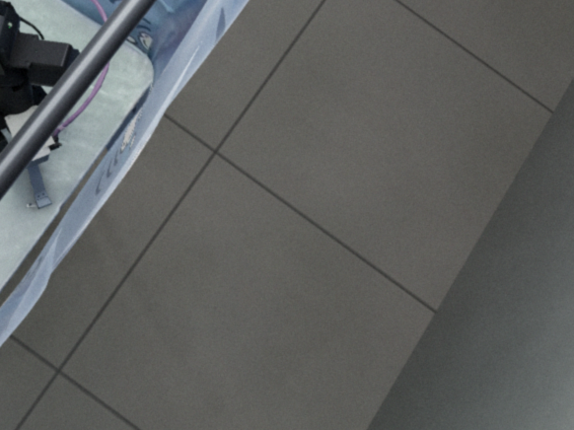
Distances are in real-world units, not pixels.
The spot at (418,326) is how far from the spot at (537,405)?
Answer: 0.91 meters
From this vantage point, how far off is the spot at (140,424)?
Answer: 2.74 meters
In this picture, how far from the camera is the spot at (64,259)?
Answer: 2.79 meters
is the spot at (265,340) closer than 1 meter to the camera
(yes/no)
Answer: No
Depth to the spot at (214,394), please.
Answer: 2.81 meters
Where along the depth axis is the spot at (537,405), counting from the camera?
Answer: 2.09 meters
